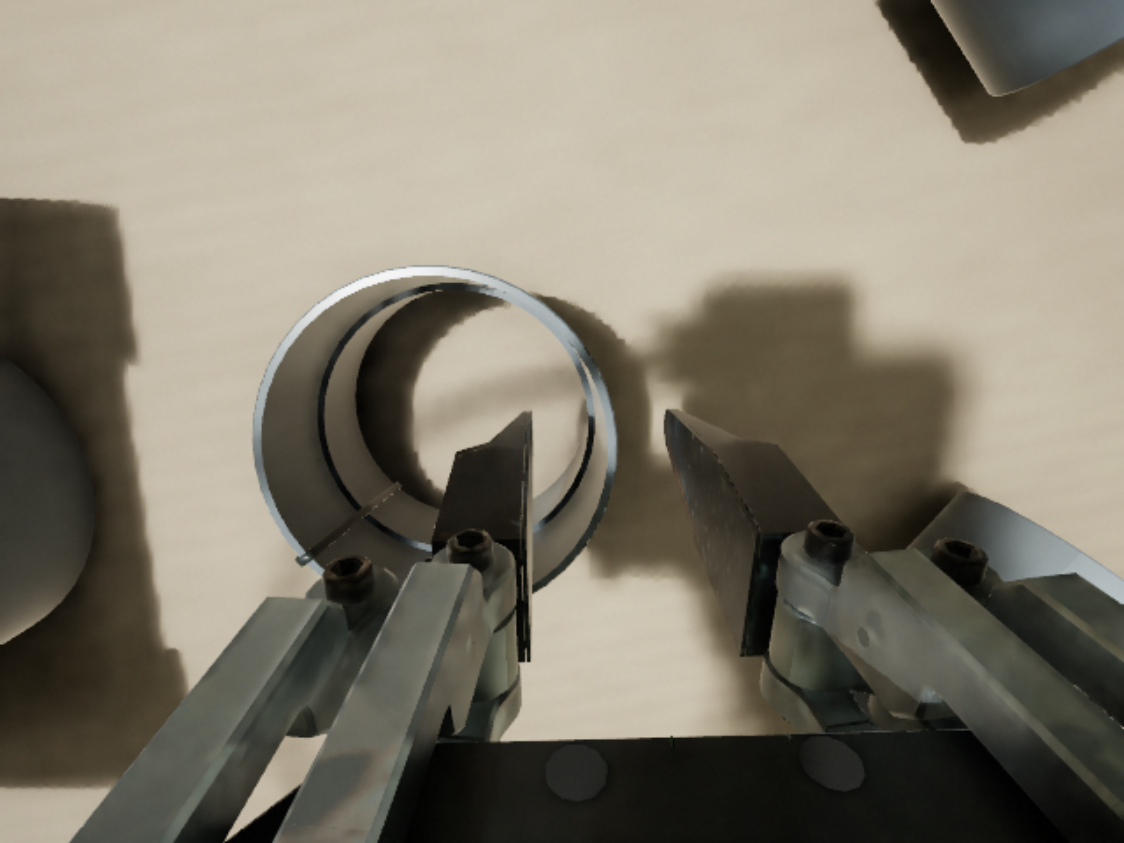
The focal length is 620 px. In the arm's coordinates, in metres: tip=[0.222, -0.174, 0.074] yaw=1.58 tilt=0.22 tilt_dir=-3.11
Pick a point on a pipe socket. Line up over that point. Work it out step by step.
Pipe socket: pixel (331, 501)
Spot straight below the gripper: (591, 406)
Offset right in the image ≈ -0.065 m
Offset up in the image ≈ -0.020 m
Image right, in the arm's axes = (cos(yaw), sin(yaw)) = (cos(1.58), sin(1.58)) = (-0.009, 1.000)
Image up, in the arm's axes = (-sin(yaw), cos(yaw)) = (-1.000, -0.009)
Move = offset right × image right + offset up × image up = -0.065 × (-0.009, 1.000) + (-0.020) × (-1.000, -0.009) = (0.021, -0.065) m
New position = tip + move = (0.222, -0.174) + (0.021, -0.065) = (0.243, -0.239) m
Distance to move = √(0.021² + (-0.065)²) = 0.068 m
Lined up before moving (within 0.02 m)? 0.068 ≥ 0.02, so no
